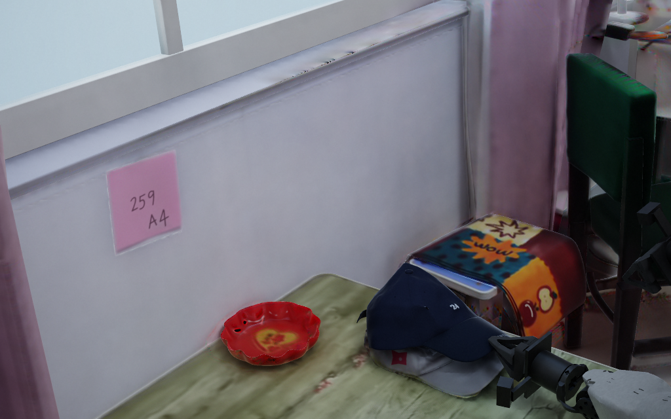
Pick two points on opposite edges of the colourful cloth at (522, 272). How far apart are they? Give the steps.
Real span ≈ 35.2 cm
Edges: (456, 229), (577, 307)
Span in the image = √((577 - 456)² + (307 - 229)²) = 144 px
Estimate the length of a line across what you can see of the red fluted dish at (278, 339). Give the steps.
Real span ≈ 19.1 cm
Edges: (220, 335), (319, 331)
Span in the image = √((319 - 220)² + (335 - 331)²) = 99 px
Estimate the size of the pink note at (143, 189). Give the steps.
Real span ≈ 15.1 cm
Edges: (140, 160), (149, 242)
Span in the image = √((149 - 140)² + (242 - 160)²) = 82 px
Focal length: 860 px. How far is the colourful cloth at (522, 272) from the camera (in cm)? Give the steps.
Depth = focal length × real span / span in the image = 860 × 35.2 / 144 = 210.2 cm
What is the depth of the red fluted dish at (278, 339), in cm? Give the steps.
Depth = focal length × real span / span in the image = 860 × 19.1 / 99 = 165.9 cm
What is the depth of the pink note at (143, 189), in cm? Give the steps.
Depth = focal length × real span / span in the image = 860 × 15.1 / 82 = 158.4 cm
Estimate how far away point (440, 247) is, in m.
2.12
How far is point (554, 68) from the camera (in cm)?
212.7
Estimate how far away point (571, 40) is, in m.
2.23
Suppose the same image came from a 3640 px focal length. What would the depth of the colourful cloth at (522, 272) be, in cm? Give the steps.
Depth = focal length × real span / span in the image = 3640 × 35.2 / 144 = 889.8 cm
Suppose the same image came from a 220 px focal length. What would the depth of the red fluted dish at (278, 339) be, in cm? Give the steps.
Depth = focal length × real span / span in the image = 220 × 19.1 / 99 = 42.4 cm
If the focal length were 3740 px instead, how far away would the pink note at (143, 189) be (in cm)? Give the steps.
Depth = focal length × real span / span in the image = 3740 × 15.1 / 82 = 688.7 cm
